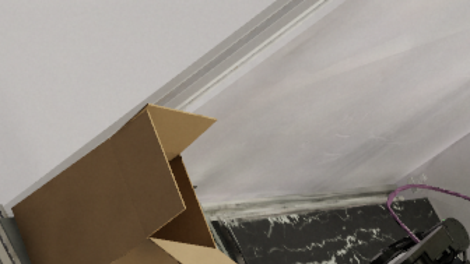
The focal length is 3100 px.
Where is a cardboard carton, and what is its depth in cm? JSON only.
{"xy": [101, 218], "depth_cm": 437.8}
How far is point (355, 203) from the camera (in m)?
5.372
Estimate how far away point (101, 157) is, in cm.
438.8
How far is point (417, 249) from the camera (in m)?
4.513
